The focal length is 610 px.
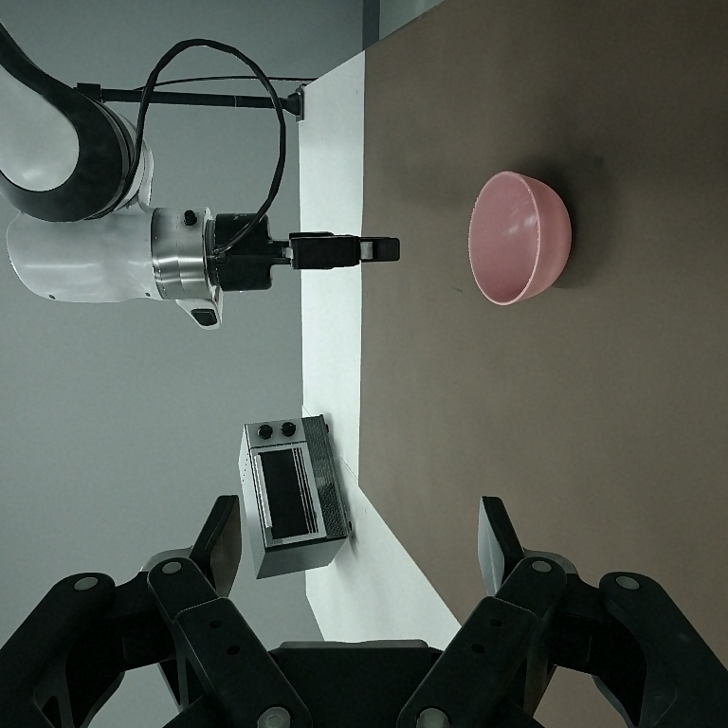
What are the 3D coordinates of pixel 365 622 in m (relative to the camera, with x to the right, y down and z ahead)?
(0.003, 0.535, 1.260)

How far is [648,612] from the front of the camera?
0.130 meters

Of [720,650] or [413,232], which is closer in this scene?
[720,650]

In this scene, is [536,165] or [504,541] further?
[536,165]

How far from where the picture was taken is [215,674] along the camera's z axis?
0.355ft

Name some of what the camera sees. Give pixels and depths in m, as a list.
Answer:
- oven (282, 462): 1.325 m
- pink bowl (520, 233): 0.604 m

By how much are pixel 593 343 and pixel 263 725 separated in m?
0.493

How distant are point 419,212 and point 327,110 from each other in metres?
0.497

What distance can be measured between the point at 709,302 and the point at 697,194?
0.247 feet

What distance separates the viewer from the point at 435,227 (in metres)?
0.804

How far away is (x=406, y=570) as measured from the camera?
101.4 centimetres

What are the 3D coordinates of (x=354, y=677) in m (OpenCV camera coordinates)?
(-0.002, 0.060, 0.116)

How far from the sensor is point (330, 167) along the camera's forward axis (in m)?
1.231

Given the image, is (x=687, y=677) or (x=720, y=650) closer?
(x=687, y=677)

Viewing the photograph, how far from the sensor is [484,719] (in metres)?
0.102

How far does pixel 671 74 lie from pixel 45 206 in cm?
46.8

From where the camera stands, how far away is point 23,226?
546mm

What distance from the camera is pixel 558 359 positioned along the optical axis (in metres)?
0.581
